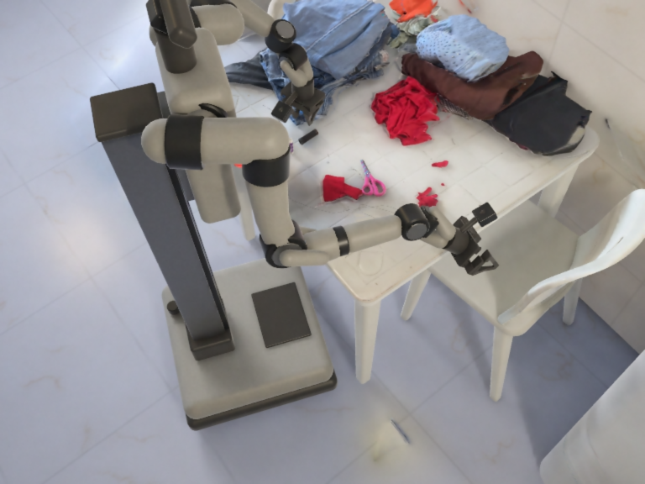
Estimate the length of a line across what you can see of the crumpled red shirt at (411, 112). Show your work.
True span: about 16.1 cm
Opposite edges: (386, 126), (434, 100)
Span in pixels = sqrt((434 - 386)^2 + (126 - 100)^2) = 55 px
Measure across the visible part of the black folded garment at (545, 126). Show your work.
True span: about 20.4 cm
Opposite edges: (520, 96), (566, 152)
Span in pixels = sqrt((566 - 520)^2 + (152 - 96)^2) = 72 px
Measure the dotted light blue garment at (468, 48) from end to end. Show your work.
True span: about 24.1 cm
Opposite edges: (425, 27), (502, 65)
Span in pixels = sqrt((502 - 425)^2 + (65 - 27)^2) = 86 px
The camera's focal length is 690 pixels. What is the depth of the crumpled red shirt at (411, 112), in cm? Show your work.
Distance = focal length * true span / span in pixels = 690 * 16.1 / 55 = 202.0 cm
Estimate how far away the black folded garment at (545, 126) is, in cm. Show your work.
Distance = focal length * true span / span in pixels = 690 * 20.4 / 72 = 195.5 cm
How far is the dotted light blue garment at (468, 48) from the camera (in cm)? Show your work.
Distance = focal length * true span / span in pixels = 690 * 24.1 / 86 = 193.4 cm
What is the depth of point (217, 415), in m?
2.13
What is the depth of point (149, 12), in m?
1.15
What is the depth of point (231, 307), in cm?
223.1
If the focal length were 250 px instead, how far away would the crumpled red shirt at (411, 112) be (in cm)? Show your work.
Distance = focal length * true span / span in pixels = 250 * 16.1 / 55 = 73.2 cm
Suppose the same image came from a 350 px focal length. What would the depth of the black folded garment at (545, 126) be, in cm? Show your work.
Distance = focal length * true span / span in pixels = 350 * 20.4 / 72 = 99.2 cm
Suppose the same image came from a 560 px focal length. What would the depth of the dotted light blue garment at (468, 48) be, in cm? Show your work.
Distance = focal length * true span / span in pixels = 560 * 24.1 / 86 = 156.9 cm
